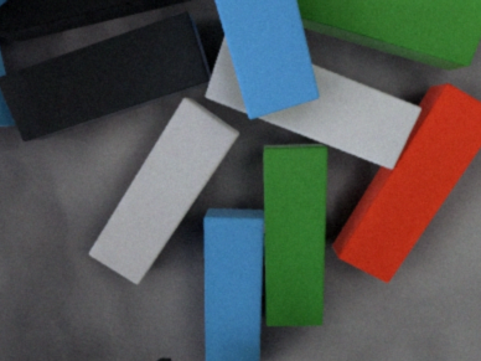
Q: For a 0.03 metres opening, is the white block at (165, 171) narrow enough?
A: yes
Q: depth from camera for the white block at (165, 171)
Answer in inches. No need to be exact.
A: 4 inches
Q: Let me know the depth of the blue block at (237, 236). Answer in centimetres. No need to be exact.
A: 11 centimetres
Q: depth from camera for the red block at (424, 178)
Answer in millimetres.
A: 100 millimetres
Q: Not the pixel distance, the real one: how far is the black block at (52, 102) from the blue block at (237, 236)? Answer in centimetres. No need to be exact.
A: 6 centimetres
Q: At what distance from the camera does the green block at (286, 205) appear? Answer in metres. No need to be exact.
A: 0.10 metres
